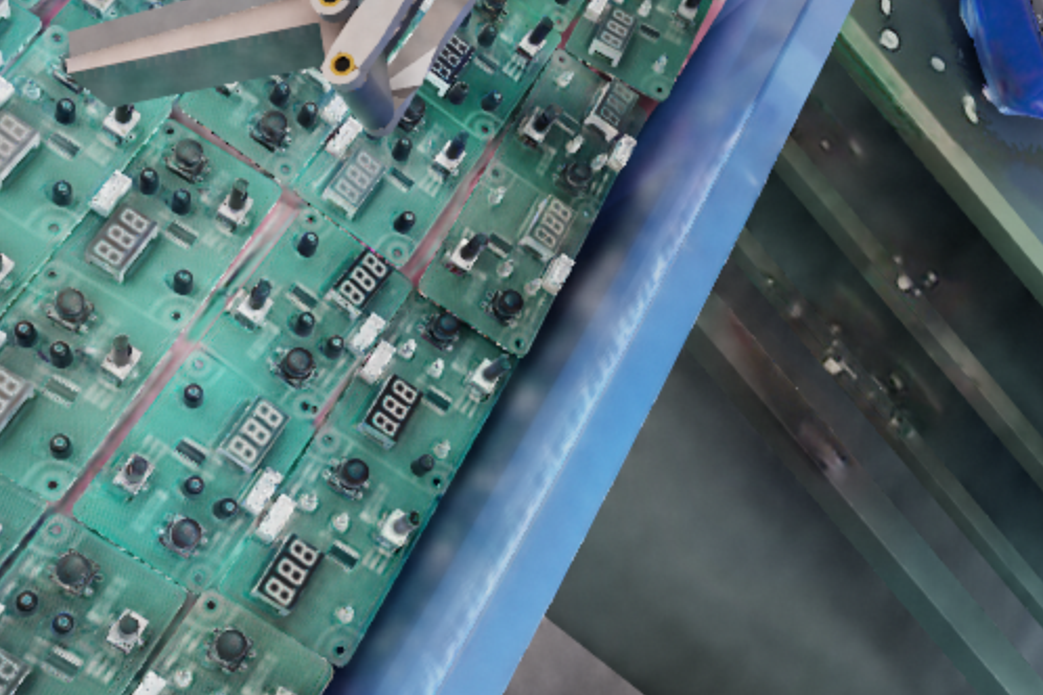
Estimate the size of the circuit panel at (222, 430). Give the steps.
True size: about 13.8 cm
Opposite edges: (134, 555), (357, 242)
Apparent size = sqrt((357 - 134)^2 + (555 - 242)^2) = 384 px
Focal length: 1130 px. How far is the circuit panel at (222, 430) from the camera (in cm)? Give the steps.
Distance = focal length * true size / apparent size = 1130 * 13.8 / 384 = 40.6 cm
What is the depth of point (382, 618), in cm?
38.8
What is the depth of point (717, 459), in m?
1.280
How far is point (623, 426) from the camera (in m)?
0.350
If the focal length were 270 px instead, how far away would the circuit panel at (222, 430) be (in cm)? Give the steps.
Distance = focal length * true size / apparent size = 270 * 13.8 / 384 = 9.7 cm
